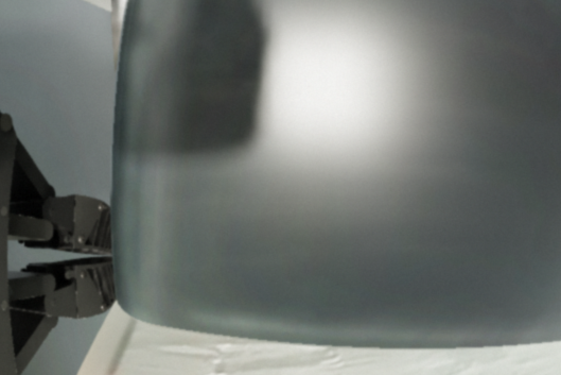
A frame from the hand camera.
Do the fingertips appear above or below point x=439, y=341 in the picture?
above
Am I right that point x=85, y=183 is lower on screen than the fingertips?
no
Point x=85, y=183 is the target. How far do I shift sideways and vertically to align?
82 millimetres to the left; 64 millimetres up
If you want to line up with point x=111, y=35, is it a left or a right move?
left
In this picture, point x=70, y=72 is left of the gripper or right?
left
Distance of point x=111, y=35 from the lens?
about 297 millimetres
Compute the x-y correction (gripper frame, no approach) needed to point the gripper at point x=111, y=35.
91 millimetres to the left; 243 millimetres up
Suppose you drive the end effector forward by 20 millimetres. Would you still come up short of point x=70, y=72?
yes
